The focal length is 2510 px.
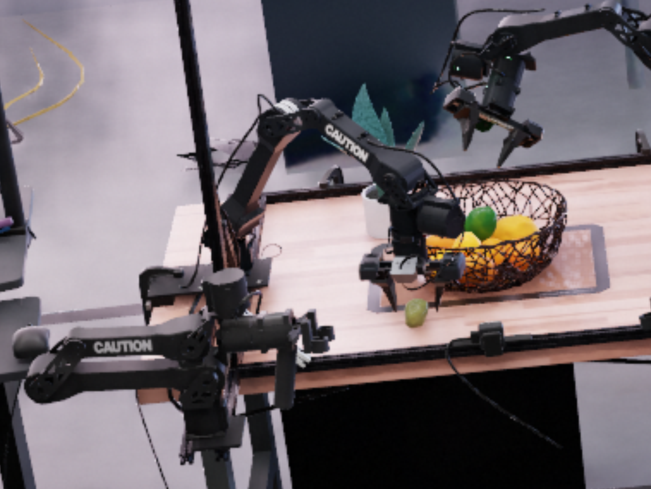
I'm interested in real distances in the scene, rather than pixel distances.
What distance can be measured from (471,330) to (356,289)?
0.297m

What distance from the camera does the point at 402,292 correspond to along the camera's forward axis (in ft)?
14.581

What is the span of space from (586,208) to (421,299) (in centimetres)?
51.1

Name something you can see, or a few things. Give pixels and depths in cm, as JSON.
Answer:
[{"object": "dark brown wire basket", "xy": [507, 265], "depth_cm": 432.8}, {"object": "computer mouse", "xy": [23, 347], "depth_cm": 415.1}]

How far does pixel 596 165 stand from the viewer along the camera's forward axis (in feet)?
15.913

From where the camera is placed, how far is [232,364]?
4215mm

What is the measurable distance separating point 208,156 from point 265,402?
1054mm

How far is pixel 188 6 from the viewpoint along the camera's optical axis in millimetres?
3972

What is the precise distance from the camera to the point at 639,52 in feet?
14.307

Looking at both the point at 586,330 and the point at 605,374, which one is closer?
the point at 586,330

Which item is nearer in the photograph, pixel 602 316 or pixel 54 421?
pixel 602 316

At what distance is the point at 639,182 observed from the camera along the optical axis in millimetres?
4765

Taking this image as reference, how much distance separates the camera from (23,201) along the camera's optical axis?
4.710 m

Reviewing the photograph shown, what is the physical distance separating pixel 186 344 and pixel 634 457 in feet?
6.097

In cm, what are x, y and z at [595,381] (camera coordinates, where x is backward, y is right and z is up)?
(-584.6, 62.9, -32.0)

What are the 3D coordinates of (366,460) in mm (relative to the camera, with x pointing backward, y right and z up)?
(-5218, 86, -450)

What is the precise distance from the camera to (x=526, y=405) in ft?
16.934

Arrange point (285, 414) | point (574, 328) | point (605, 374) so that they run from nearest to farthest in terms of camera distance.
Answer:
point (574, 328)
point (285, 414)
point (605, 374)
